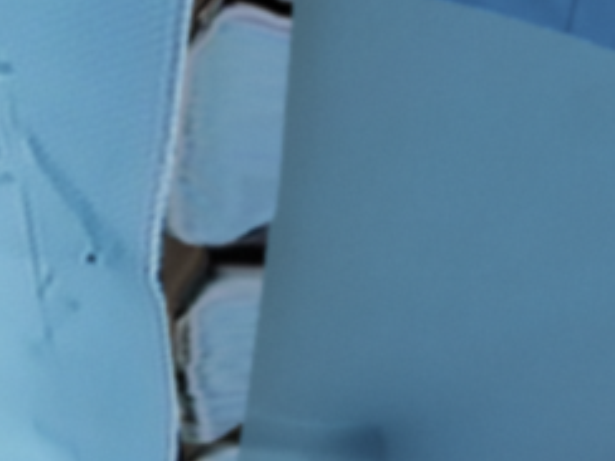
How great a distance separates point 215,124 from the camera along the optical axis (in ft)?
0.245

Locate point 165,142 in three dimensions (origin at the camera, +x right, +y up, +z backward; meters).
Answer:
(-0.018, 0.012, -0.067)

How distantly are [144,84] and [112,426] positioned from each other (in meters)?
0.069

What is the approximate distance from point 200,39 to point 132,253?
0.117 ft

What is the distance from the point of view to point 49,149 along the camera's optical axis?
0.216 feet

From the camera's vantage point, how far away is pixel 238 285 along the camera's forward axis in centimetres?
11.1

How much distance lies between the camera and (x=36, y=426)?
9.6 cm

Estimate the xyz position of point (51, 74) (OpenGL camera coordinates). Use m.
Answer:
(-0.032, 0.020, -0.061)

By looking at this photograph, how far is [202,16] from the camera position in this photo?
3.27 inches

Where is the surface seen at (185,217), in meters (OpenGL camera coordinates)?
(-0.018, 0.002, -0.076)

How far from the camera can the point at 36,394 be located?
0.091m

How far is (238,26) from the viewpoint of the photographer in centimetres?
8.2

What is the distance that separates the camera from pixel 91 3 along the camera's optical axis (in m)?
0.057

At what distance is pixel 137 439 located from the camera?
0.099 m
